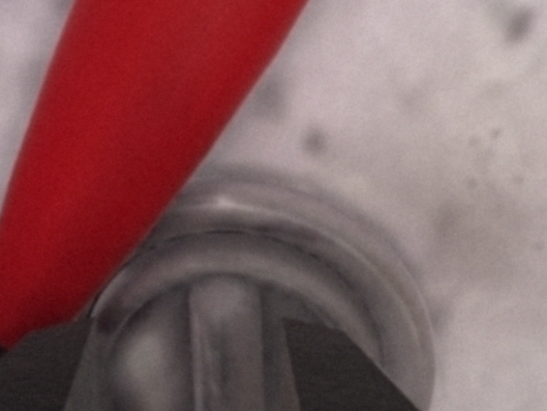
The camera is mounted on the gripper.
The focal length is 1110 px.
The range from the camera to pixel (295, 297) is 0.142m.
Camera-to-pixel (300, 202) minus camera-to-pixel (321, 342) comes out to 0.021m.
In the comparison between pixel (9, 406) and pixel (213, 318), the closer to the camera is pixel (9, 406).
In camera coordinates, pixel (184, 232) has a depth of 0.141m.
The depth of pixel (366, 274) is 0.142m.
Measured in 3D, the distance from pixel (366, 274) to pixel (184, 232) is 0.024m.
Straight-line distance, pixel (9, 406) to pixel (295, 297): 0.051m.
